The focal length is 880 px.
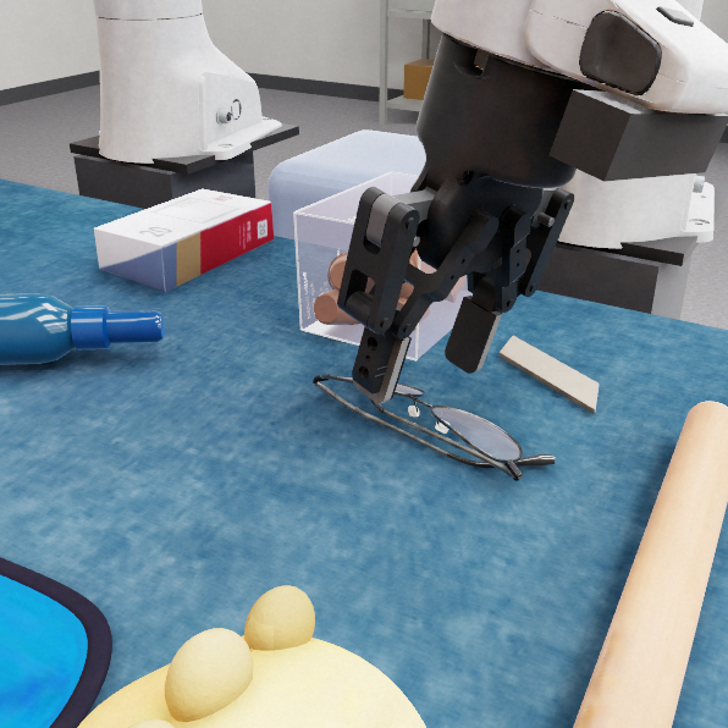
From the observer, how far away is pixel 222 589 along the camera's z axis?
359mm

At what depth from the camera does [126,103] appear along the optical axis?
0.91 meters

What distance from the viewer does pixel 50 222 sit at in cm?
76.4

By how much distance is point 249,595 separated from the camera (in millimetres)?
355

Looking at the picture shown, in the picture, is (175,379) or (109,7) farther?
(109,7)

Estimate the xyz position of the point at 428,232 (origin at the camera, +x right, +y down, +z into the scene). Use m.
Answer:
(0.029, -0.059, 0.395)

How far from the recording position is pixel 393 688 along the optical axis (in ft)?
0.73

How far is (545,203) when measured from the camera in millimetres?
446

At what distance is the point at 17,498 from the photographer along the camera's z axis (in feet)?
1.35

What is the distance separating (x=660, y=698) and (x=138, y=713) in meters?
0.17

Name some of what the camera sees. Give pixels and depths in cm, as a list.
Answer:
- beige slab (522, 358): 52.8 cm
- eyeglasses (469, 426): 43.0 cm
- blue bottle (40, 336): 50.7 cm
- light tan wooden rod (629, 715): 26.8 cm

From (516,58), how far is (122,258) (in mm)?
388

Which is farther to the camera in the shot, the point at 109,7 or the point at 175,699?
the point at 109,7

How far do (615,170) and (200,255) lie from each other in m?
0.40

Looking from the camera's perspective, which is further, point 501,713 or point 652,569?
point 652,569

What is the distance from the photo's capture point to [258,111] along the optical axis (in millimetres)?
1036

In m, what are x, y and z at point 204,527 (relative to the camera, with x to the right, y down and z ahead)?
(-0.072, 0.073, 0.394)

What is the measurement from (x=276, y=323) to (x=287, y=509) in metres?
0.20
